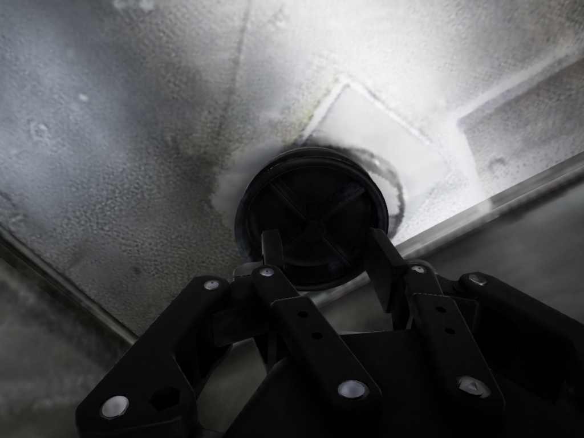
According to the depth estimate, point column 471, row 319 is 12.0 cm from the camera.
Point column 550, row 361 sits 11.3 cm from the camera.
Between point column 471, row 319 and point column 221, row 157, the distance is 14.6 cm.
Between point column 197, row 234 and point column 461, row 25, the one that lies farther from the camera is point column 197, row 234.
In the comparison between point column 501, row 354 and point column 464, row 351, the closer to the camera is point column 464, row 351.
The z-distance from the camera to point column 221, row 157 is 20.0 cm.
